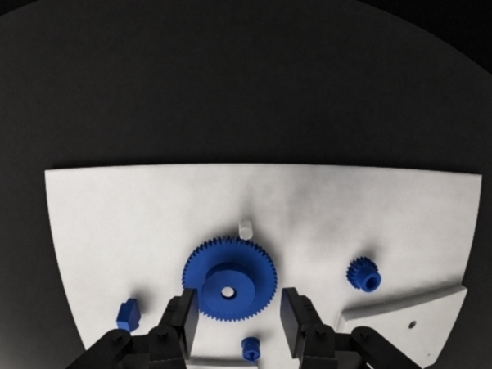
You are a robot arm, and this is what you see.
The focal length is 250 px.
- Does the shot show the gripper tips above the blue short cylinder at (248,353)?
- Yes.
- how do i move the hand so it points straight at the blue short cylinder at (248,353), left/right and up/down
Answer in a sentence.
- Correction is 8 mm right and 62 mm down.
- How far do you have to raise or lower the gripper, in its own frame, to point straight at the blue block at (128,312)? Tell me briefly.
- Looks like 24 mm down.
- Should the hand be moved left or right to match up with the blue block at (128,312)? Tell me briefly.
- Left for the blue block at (128,312).
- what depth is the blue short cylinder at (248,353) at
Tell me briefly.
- Roughly 158 mm.
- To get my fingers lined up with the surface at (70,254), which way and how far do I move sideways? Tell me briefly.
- Probably 133 mm left.
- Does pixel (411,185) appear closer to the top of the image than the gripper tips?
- Yes.
